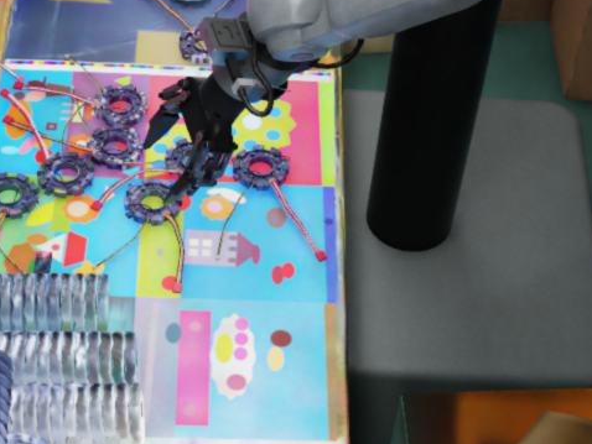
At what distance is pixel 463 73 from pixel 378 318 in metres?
0.388

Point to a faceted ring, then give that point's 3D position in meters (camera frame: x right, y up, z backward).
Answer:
(104,323), at (-0.192, -0.102, -1.576)

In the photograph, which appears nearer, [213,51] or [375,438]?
[213,51]

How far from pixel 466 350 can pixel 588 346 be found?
0.176 metres

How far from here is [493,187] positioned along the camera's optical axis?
2.406 meters

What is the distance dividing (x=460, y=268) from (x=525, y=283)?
0.097 m

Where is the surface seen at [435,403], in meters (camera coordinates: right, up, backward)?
(0.176, -0.230, -1.987)

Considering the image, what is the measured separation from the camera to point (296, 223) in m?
1.718

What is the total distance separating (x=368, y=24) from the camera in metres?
1.378

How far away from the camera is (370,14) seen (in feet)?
4.456

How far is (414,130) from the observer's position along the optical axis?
212.6cm

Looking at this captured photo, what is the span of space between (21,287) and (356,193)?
0.894 metres

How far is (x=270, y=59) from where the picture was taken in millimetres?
1502

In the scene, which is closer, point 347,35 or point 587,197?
point 347,35

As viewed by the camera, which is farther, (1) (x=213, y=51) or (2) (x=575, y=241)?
(2) (x=575, y=241)

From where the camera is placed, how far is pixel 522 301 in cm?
226.1

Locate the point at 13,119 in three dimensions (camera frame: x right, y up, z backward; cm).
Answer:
(-32.4, 11.8, -179.8)

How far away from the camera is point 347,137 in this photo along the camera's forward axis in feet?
8.052
